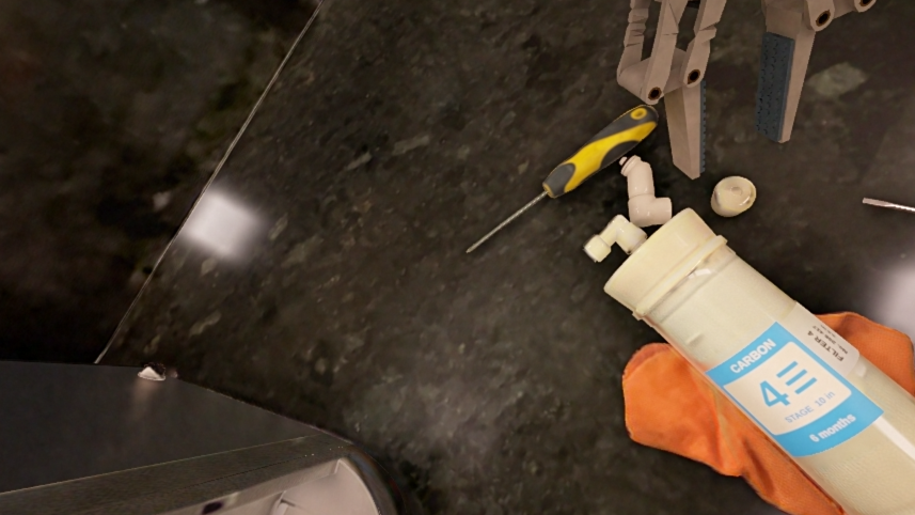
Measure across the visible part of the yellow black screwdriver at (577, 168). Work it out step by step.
Real span ≈ 15.4 cm
Endpoints: (466, 252), (655, 110)
Span in the image = sqrt((655 - 466)^2 + (252 - 110)^2) = 236 px
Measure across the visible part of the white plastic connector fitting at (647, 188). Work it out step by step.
Real span ≈ 4.1 cm
Endpoints: (644, 162), (652, 224)
Span in the image = sqrt((652 - 644)^2 + (224 - 162)^2) = 63 px
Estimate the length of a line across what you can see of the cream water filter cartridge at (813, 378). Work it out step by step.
Real span ≈ 5.6 cm
Endpoints: (767, 435), (845, 340)
Span in the image = sqrt((845 - 767)^2 + (435 - 340)^2) = 123 px
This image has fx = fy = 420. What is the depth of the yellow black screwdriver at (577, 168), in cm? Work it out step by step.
Distance from the camera = focal length * real span / span in the image = 420 * 15.4 / 236 = 27.4 cm
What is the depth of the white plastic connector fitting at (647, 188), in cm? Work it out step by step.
Distance from the camera = focal length * real span / span in the image = 420 * 4.1 / 63 = 27.3 cm
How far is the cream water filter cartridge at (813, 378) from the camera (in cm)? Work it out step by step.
Distance from the camera = focal length * real span / span in the image = 420 * 5.6 / 123 = 19.1 cm
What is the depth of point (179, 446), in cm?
19.6
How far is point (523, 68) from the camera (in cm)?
33.0
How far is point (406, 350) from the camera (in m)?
0.297
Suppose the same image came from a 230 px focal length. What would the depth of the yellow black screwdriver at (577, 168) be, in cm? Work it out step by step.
Distance from the camera = focal length * real span / span in the image = 230 * 15.4 / 236 = 15.0 cm
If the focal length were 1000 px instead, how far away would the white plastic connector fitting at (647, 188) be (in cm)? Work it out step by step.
Distance from the camera = focal length * real span / span in the image = 1000 * 4.1 / 63 = 65.1 cm
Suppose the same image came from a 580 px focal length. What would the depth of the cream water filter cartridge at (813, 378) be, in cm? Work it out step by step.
Distance from the camera = focal length * real span / span in the image = 580 * 5.6 / 123 = 26.4 cm
